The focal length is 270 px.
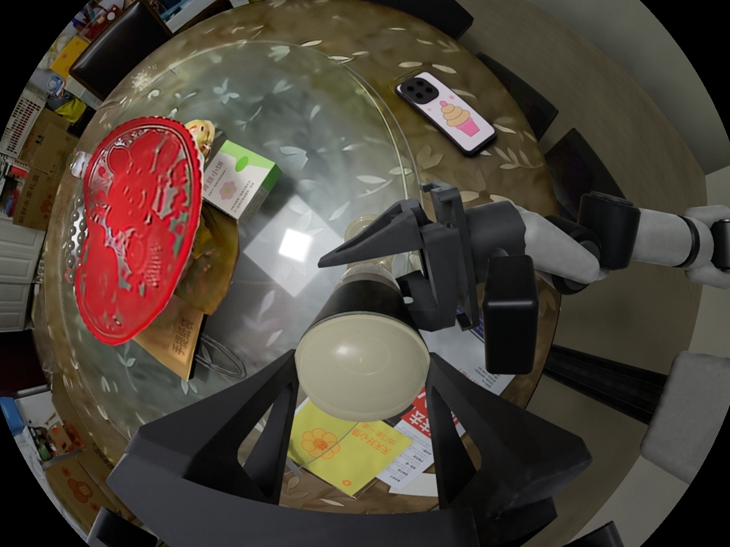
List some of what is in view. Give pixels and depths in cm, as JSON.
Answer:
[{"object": "green white box", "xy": [225, 175], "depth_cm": 31.3}, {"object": "brown paper bag", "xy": [190, 301], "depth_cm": 31.9}, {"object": "phone", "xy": [420, 94], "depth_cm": 35.1}, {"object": "red disc", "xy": [150, 261], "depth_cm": 24.0}]

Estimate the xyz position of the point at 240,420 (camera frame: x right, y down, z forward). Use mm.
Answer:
(-31, 37, 55)

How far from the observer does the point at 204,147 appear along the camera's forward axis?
13.07 inches

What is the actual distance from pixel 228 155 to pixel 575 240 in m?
0.408

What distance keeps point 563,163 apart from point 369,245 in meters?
0.900

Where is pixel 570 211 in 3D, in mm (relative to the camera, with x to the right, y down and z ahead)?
(652, -198, 657)

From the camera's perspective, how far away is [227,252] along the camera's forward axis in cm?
32.1

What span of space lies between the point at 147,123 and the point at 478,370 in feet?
1.909

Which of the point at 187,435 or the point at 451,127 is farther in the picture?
the point at 451,127

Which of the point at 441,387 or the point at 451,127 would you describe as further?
the point at 451,127

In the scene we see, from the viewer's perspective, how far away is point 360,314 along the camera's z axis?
0.098 metres

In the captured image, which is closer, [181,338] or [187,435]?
[187,435]

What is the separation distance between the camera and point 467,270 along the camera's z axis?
160mm

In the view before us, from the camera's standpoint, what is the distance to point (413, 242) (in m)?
0.152

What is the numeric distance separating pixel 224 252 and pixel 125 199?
0.573ft

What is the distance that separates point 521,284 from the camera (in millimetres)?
91

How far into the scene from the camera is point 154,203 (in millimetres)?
244

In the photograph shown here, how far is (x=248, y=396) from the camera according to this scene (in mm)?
63
